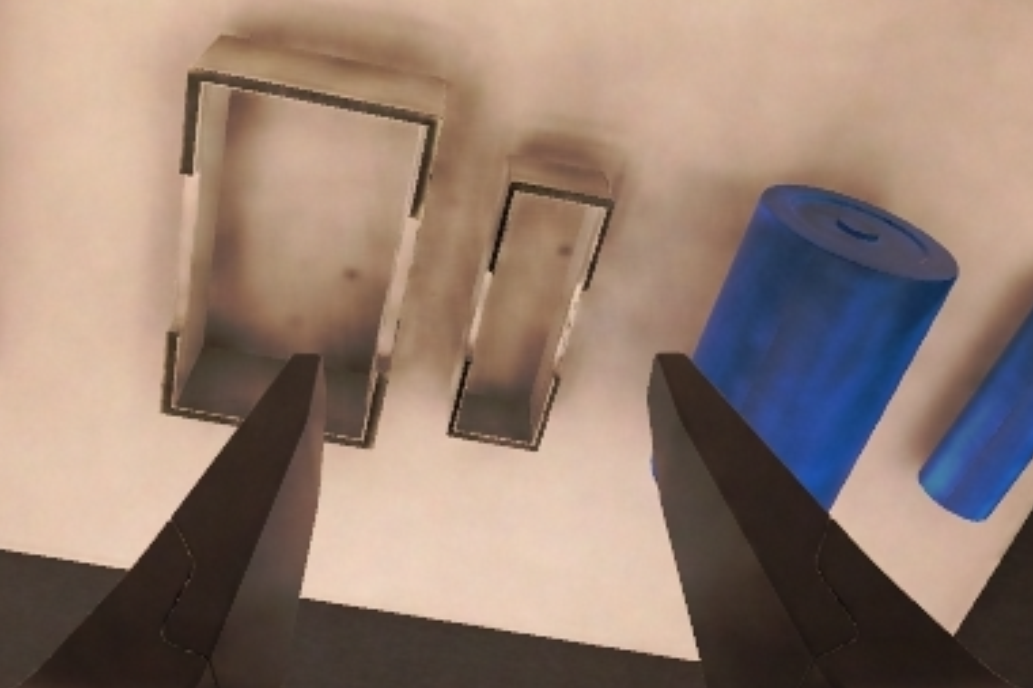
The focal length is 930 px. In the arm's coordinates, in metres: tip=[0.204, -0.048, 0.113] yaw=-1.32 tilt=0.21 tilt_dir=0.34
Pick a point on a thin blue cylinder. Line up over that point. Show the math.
Thin blue cylinder: at (969, 458)
Spot straight below the gripper: (482, 248)
Offset right in the image ≈ 0.094 m
Offset up in the image ≈ -0.040 m
Image right, in the arm's axes = (cos(yaw), sin(yaw)) = (cos(-1.32), sin(-1.32)) = (0.248, -0.969)
Image up, in the arm's axes = (-sin(yaw), cos(yaw)) = (0.969, 0.248)
Move = offset right × image right + offset up × image up = 0.094 × (0.248, -0.969) + (-0.040) × (0.969, 0.248) = (-0.015, -0.101) m
Goal = tip + move = (0.204, -0.048) + (-0.015, -0.101) = (0.189, -0.149) m
Length of the move = √((-0.015)² + (-0.101)²) = 0.102 m
Lined up already (within 0.02 m)? 0.102 ≥ 0.02, so no
